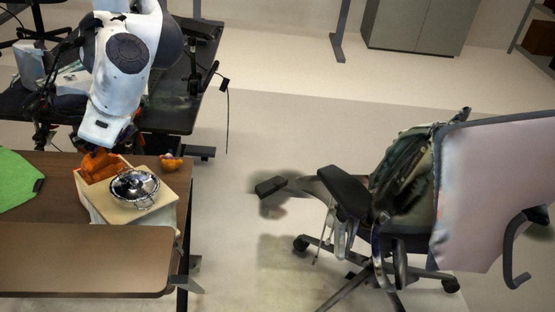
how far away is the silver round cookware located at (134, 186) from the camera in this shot 34.2 inches
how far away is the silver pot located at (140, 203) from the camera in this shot 33.4 inches
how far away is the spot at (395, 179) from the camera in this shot 48.7 inches
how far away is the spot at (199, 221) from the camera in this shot 78.1 inches
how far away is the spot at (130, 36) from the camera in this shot 27.1 inches
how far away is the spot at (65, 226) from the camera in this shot 30.7 inches
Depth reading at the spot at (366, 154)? 102.6 inches
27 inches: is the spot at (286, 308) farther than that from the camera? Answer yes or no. Yes
